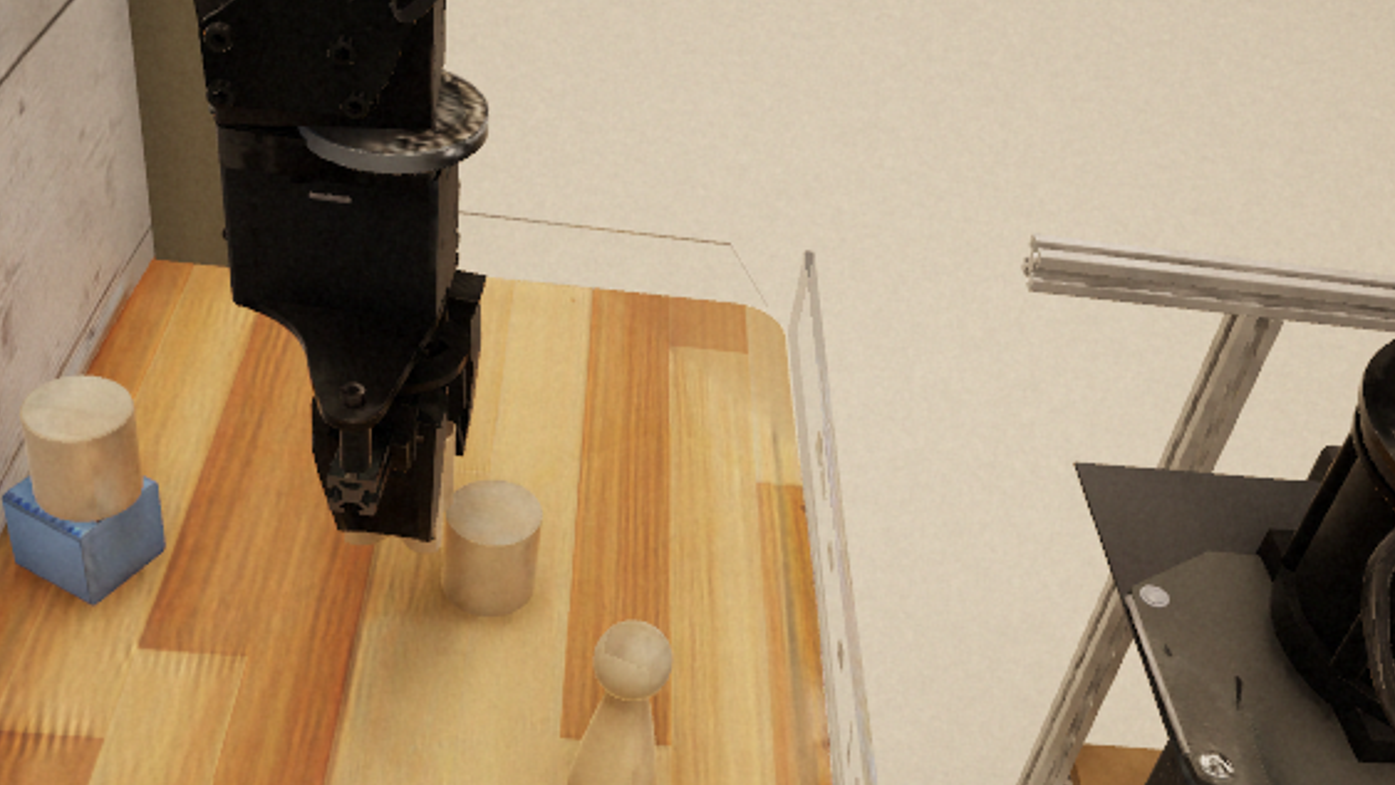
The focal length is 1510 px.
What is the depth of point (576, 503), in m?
0.499
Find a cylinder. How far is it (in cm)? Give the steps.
Position in the image: (78, 412)
Edges: (70, 376), (94, 519)
Span in the image = sqrt((94 - 70)**2 + (519 - 376)**2) = 145 px
True span ~ 4.0 cm
Distance = focal length * true span / span in the image = 1510 * 4.0 / 145 = 41.7 cm
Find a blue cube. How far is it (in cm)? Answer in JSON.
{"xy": [50, 548], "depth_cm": 42.7}
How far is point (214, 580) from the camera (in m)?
0.450
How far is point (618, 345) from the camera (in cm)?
56.9
